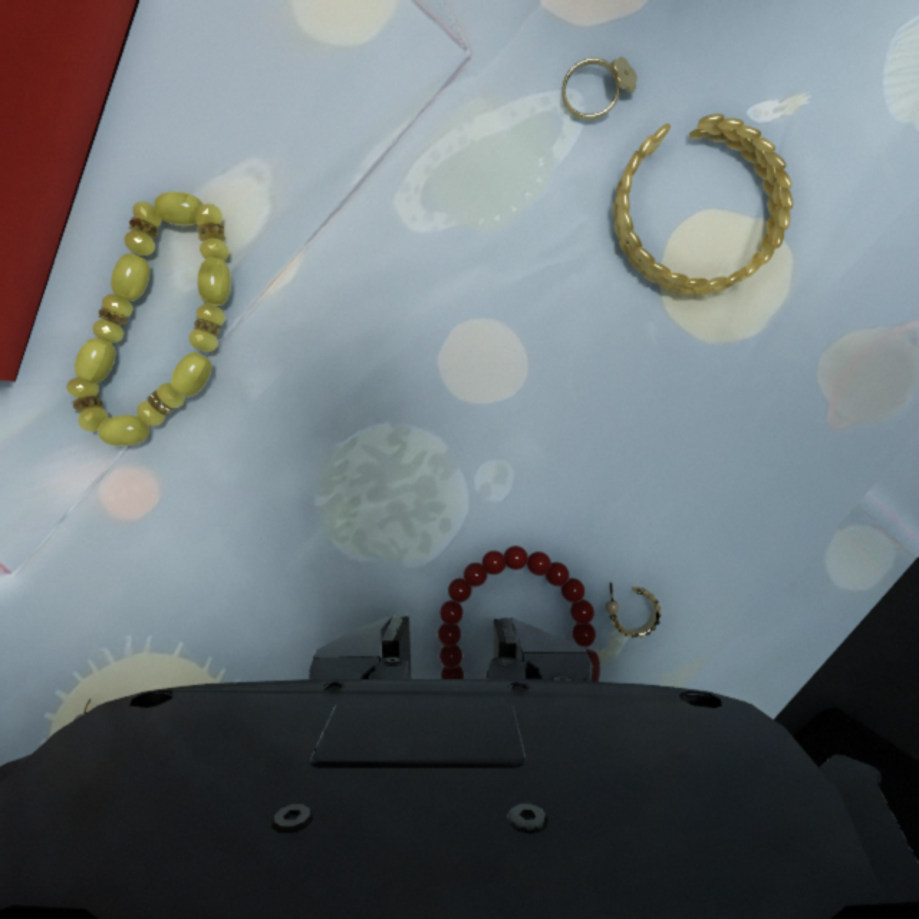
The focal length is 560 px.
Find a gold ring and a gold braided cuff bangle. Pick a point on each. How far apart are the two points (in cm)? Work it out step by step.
Gold ring: pixel (623, 73), depth ≈ 18.3 cm
Gold braided cuff bangle: pixel (633, 250), depth ≈ 18.3 cm
Gap in the image plane ≈ 5.8 cm
Depth gap = 18.3 - 18.3 = 0.0 cm
Total distance = √(gap in the image plane² + depth gap²) = √(5.8² + 0.0²) = 5.8 cm
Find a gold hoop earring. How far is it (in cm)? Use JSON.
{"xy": [612, 605], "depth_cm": 18.7}
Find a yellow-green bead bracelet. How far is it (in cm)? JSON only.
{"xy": [117, 305], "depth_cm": 18.2}
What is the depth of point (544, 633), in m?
0.144
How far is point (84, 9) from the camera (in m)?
0.170
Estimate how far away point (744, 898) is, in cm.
3.5
